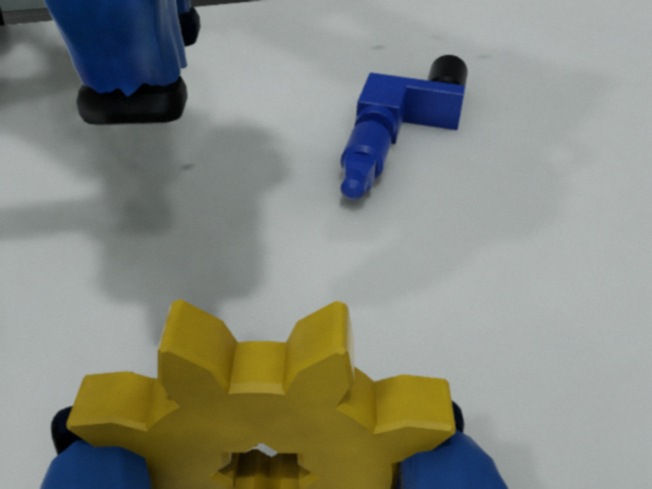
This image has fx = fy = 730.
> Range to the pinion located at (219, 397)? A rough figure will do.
I'd estimate 10cm.
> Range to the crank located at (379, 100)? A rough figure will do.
I'd estimate 27cm.
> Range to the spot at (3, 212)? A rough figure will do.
I'd estimate 23cm.
